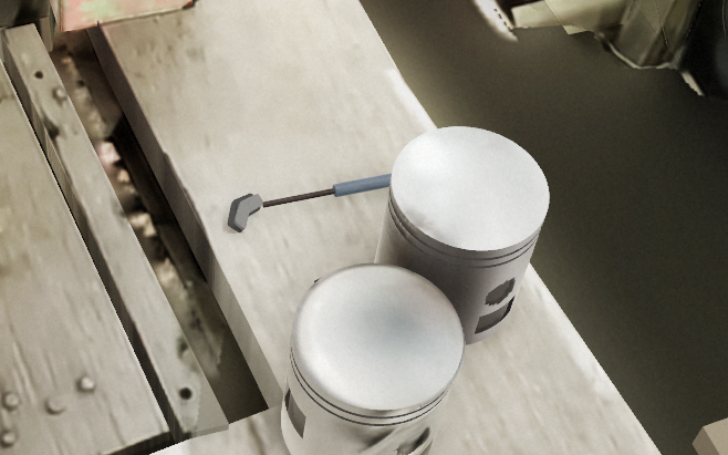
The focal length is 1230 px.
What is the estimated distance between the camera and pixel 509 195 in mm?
523

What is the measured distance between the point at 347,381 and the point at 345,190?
0.16 metres

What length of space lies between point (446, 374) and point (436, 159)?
0.10 metres

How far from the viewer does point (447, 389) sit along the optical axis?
18.99 inches

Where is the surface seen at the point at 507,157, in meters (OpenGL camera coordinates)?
(0.063, 0.030, -0.537)

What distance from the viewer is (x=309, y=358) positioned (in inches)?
18.64

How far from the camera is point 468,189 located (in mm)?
520

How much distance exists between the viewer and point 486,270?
0.52 metres

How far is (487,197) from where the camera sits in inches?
20.44

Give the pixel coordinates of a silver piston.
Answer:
(384, 422)

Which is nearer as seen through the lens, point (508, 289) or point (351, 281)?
point (351, 281)

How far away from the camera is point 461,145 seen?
538mm

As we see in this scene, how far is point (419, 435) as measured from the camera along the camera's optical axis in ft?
1.66

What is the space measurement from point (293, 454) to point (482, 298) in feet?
0.34

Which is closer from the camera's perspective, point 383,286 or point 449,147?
point 383,286

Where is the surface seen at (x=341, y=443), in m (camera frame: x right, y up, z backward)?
(-0.009, -0.084, -0.489)

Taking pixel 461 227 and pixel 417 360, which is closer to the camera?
pixel 417 360

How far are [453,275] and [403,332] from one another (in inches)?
2.10
